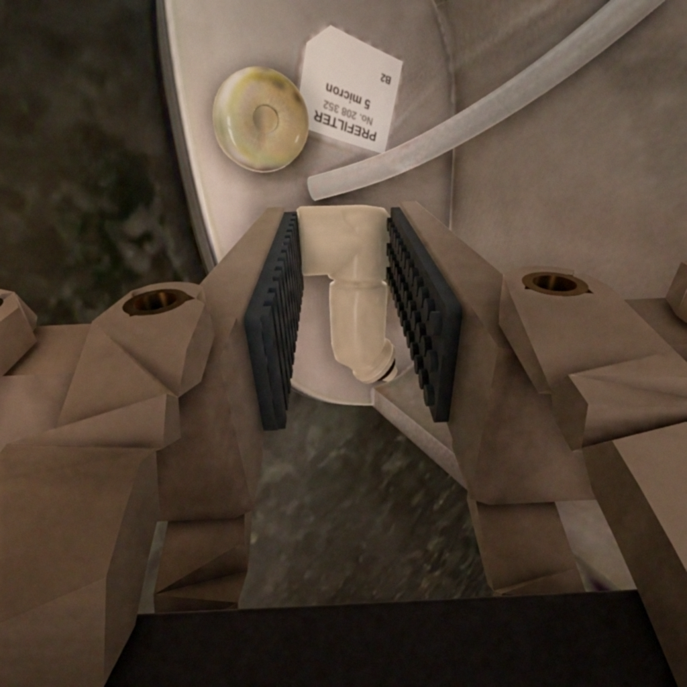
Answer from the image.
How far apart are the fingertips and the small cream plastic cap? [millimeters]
31 millimeters
